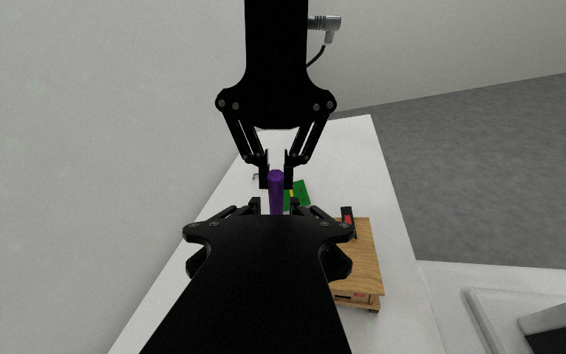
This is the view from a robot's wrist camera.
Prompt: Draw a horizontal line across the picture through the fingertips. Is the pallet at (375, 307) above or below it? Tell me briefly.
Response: In the picture, the pallet at (375, 307) is below the fingertips.

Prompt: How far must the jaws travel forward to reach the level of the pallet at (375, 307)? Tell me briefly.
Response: Roughly 0.034 m.

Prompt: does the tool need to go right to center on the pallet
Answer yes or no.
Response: yes

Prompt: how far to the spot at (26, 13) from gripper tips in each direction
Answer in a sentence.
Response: I'd say 0.348 m to the left, 0.240 m up and 0.113 m forward.

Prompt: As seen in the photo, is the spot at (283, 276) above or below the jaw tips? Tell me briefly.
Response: The spot at (283, 276) appears below the jaw tips in the photo.

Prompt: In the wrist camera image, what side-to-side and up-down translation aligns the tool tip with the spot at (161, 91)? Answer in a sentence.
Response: Translate 0.283 m to the left and 0.194 m up.

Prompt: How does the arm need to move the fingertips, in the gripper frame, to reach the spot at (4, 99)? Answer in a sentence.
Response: Move 0.348 m to the left, 0.117 m up and 0.076 m forward.

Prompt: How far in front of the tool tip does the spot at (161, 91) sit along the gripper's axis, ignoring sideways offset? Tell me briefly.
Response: 0.279 m.

